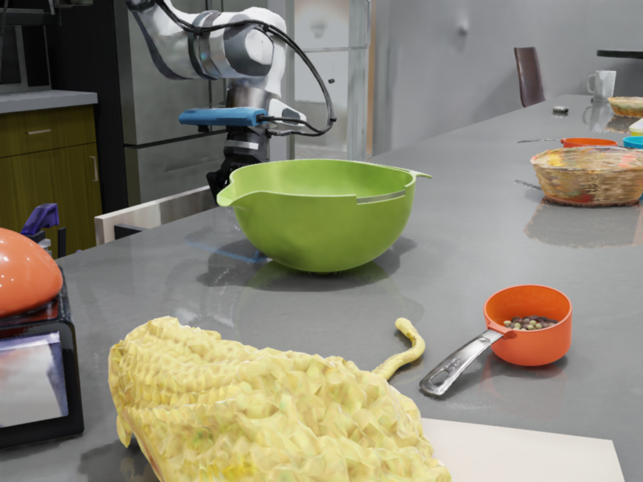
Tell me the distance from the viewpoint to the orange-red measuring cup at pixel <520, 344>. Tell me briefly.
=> Close to 491 mm.
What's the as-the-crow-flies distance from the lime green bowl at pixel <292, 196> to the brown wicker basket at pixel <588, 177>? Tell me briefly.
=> About 506 mm apart.
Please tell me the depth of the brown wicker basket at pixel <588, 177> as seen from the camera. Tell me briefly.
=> About 952 mm.
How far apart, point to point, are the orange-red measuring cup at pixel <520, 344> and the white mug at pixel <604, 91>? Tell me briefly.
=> About 2213 mm, straight-line.
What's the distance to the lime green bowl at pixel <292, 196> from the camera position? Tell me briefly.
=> Maybe 627 mm.
